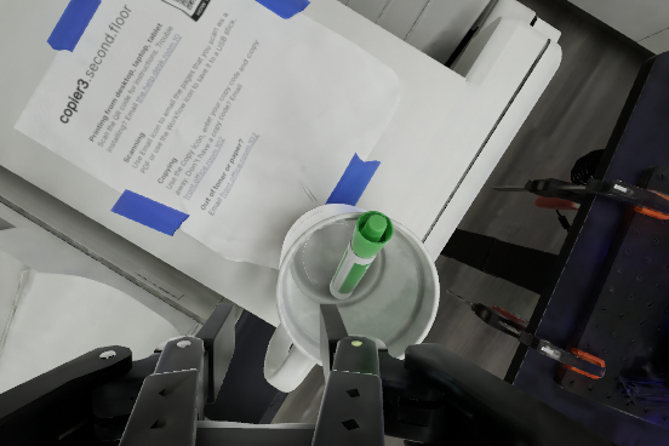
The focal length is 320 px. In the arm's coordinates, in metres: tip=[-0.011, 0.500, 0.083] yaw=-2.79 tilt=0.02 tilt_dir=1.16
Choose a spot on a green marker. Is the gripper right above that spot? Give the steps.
Green marker: pixel (342, 291)
Spot straight below the gripper: (280, 300)
Offset right in the picture ≈ 0.042 m
Offset up in the picture ≈ -0.015 m (measured parallel to the ground, though from here the point appears above the landing spot)
Picture right, in the arm's axes = (cos(yaw), sin(yaw)) = (cos(-2.79), sin(-2.79)) = (-0.939, -0.344)
Picture up, in the arm's axes = (-sin(yaw), cos(yaw)) = (0.344, -0.939)
Move = offset right × picture right + offset up × picture up = 0.042 × (-0.939, -0.344) + (-0.015) × (0.344, -0.939) = (-0.045, 0.000) m
New position = tip + move = (-0.011, 0.500) + (-0.045, 0.000) = (-0.056, 0.500) m
Length of the move = √((-0.045)² + 0.000²) = 0.045 m
Lined up (within 0.02 m)? 0.045 ≥ 0.02, so no
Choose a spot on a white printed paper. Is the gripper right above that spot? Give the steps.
White printed paper: pixel (273, 123)
Spot straight below the gripper: (280, 300)
Offset right in the picture ≈ -0.012 m
Offset up in the picture ≈ 0.117 m
Picture right, in the arm's axes = (cos(yaw), sin(yaw)) = (cos(-2.79), sin(-2.79)) = (-0.939, -0.344)
Picture up, in the arm's axes = (-sin(yaw), cos(yaw)) = (0.344, -0.939)
Move = offset right × picture right + offset up × picture up = -0.012 × (-0.939, -0.344) + 0.117 × (0.344, -0.939) = (0.052, -0.106) m
New position = tip + move = (-0.011, 0.500) + (0.052, -0.106) = (0.041, 0.394) m
Length of the move = √(0.052² + (-0.106)²) = 0.118 m
Lined up (within 0.02 m)? 0.118 ≥ 0.02, so no
